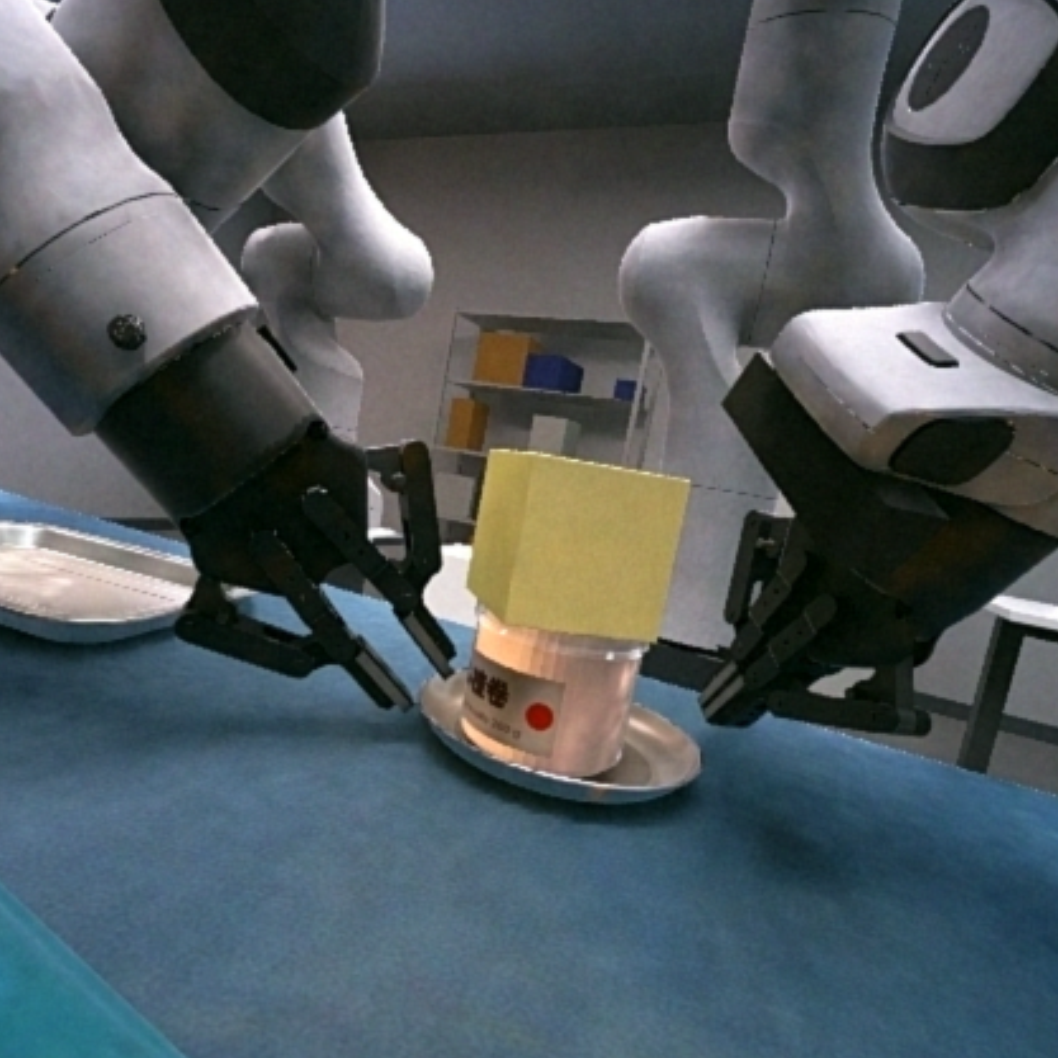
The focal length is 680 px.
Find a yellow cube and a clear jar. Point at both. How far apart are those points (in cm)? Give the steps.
Yellow cube: at (574, 518), depth ≈ 27.3 cm
Clear jar: at (561, 734), depth ≈ 29.1 cm
Offset across the image ≈ 9.2 cm
Depth offset = 29.1 - 27.3 = 1.8 cm
Total distance = √(offset across the image² + depth offset²) = √(9.2² + 1.8²) = 9.4 cm
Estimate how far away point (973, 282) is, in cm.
22.6
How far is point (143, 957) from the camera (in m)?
0.165
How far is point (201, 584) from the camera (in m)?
0.281
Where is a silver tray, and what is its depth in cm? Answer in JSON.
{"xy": [97, 607], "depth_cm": 43.0}
